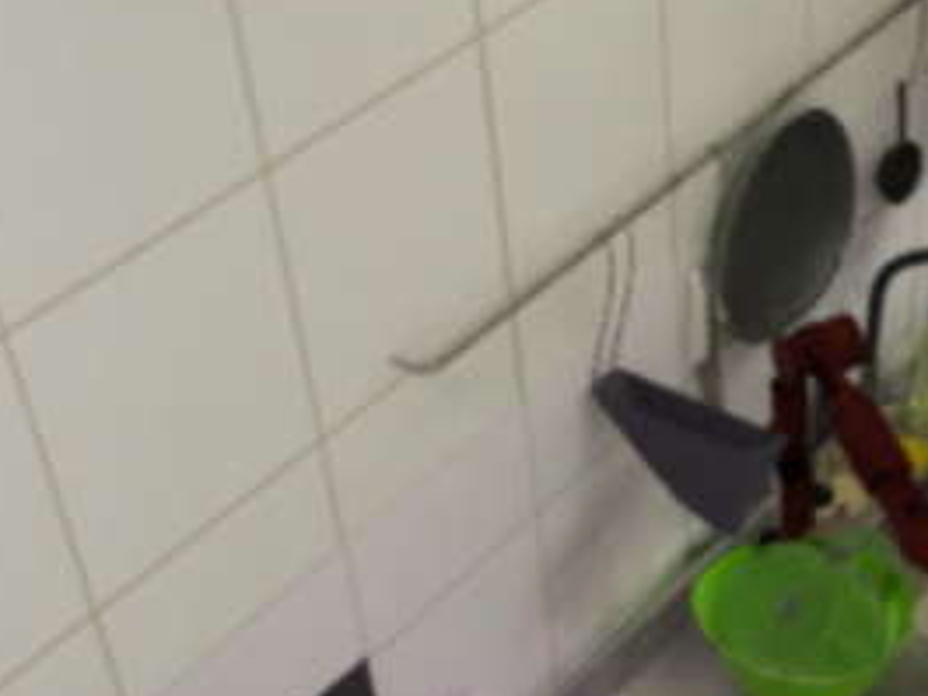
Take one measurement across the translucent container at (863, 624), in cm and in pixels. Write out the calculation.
Actual size ≈ 21.0 cm
Edge pixels: (717, 603), (882, 603)
Size in the image = 882 − 717 = 165 px
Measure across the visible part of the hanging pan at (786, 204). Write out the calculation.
Actual size ≈ 30.6 cm
Edge pixels: (751, 345), (815, 109)
Size in the image = √((815 − 751)² + (345 − 109)²) = 245 px
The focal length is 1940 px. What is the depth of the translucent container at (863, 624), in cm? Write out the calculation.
Distance from the camera = focal length × actual size / size in the image = 1940 × 21.0 / 165 = 246.9 cm
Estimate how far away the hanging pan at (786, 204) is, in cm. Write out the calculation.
Distance from the camera = focal length × actual size / size in the image = 1940 × 30.6 / 245 = 242.3 cm
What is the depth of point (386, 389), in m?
1.99
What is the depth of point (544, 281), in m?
2.06
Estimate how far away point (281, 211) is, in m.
1.77
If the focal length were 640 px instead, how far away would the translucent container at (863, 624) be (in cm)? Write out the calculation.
Distance from the camera = focal length × actual size / size in the image = 640 × 21.0 / 165 = 81.5 cm
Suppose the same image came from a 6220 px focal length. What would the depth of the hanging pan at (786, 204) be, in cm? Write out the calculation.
Distance from the camera = focal length × actual size / size in the image = 6220 × 30.6 / 245 = 776.9 cm
